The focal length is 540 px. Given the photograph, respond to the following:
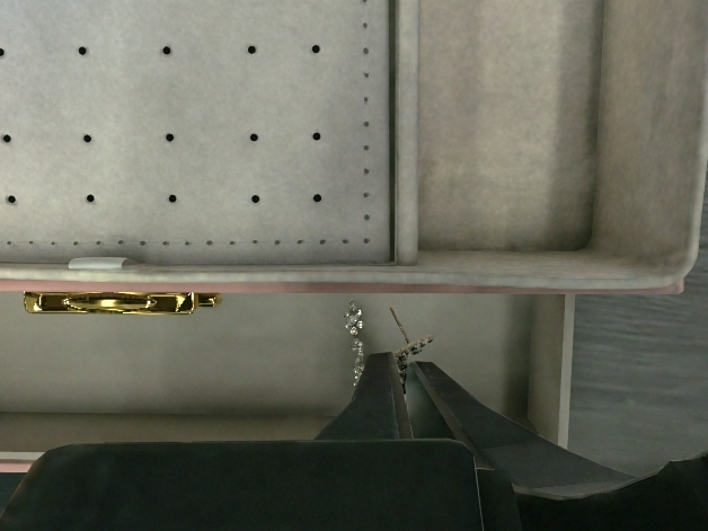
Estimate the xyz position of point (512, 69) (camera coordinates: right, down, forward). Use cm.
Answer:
(3.9, -4.8, 13.2)

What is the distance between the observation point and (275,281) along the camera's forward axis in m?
0.10

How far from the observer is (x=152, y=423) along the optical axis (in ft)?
0.58

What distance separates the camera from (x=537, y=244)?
13.7 centimetres

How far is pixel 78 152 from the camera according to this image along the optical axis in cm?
10.7

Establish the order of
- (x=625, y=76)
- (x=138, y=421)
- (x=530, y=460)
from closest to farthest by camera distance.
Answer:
1. (x=530, y=460)
2. (x=625, y=76)
3. (x=138, y=421)

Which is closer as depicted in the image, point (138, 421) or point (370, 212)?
point (370, 212)

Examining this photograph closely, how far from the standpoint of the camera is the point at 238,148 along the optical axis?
10.6 cm

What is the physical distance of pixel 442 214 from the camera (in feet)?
0.45

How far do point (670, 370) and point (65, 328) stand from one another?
0.21 metres

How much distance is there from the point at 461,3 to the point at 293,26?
5.0 centimetres

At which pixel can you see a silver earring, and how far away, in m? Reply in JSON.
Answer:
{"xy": [405, 351], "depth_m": 0.133}

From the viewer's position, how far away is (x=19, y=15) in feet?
0.34

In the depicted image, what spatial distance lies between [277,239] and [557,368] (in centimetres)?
9.2

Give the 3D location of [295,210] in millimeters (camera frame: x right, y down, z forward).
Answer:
(-12, -11, 107)

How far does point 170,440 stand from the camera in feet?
0.54

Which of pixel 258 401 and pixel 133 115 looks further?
pixel 258 401

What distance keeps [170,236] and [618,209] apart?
98 millimetres
